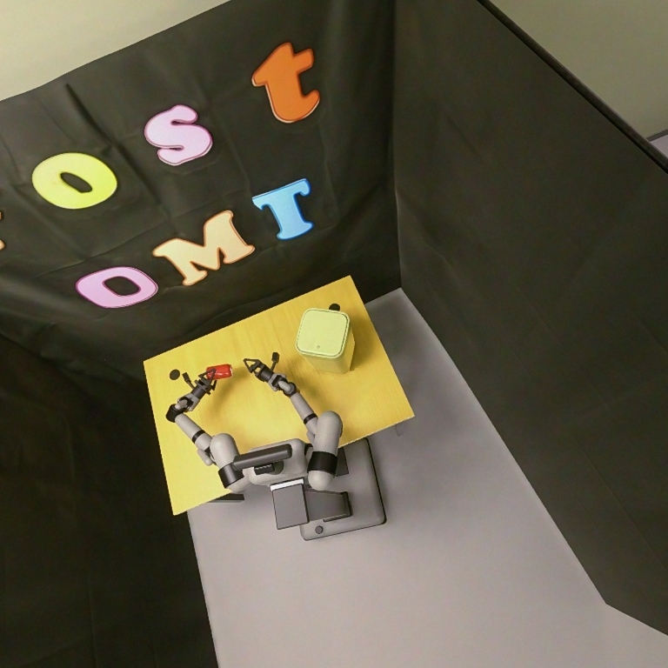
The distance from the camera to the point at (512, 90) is 1.0 m.
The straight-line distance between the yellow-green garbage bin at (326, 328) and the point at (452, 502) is 1.4 m.
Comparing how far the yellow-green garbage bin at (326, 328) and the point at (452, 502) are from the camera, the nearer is the yellow-green garbage bin at (326, 328).
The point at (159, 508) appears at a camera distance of 2.4 m.
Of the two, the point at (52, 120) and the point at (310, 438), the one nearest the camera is the point at (52, 120).
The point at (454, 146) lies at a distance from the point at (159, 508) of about 2.3 m.
